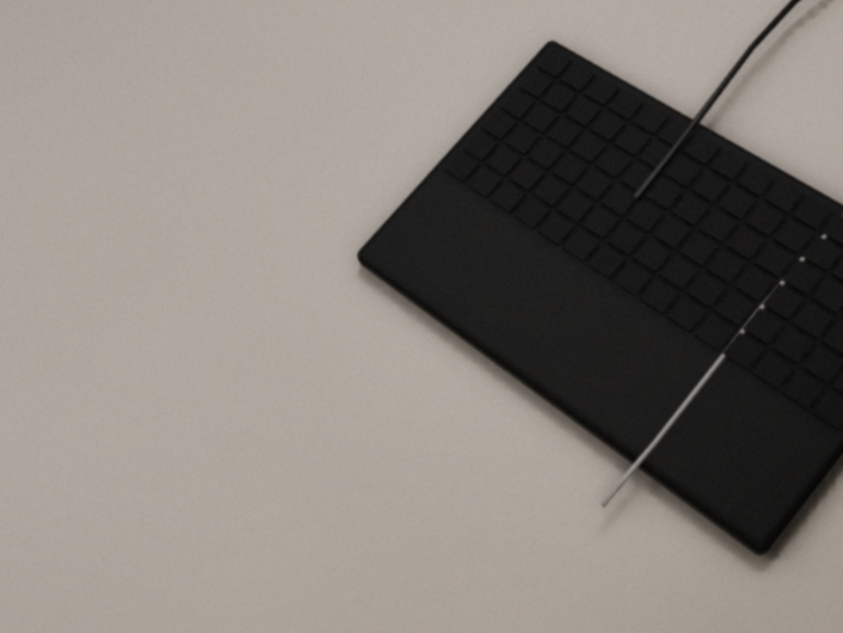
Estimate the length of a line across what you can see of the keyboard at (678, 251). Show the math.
Real size ≈ 19.9 cm
Edges: (561, 411), (750, 153)
Apparent size = √((750 − 561)² + (411 − 153)²) = 320 px
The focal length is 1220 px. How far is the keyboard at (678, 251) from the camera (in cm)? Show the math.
Depth = focal length × real size / apparent size = 1220 × 19.9 / 320 = 75.9 cm
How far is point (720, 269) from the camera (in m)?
0.711
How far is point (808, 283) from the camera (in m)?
0.695
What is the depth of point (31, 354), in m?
0.813
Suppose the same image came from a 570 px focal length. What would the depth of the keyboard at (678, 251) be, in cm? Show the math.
Depth = focal length × real size / apparent size = 570 × 19.9 / 320 = 35.4 cm
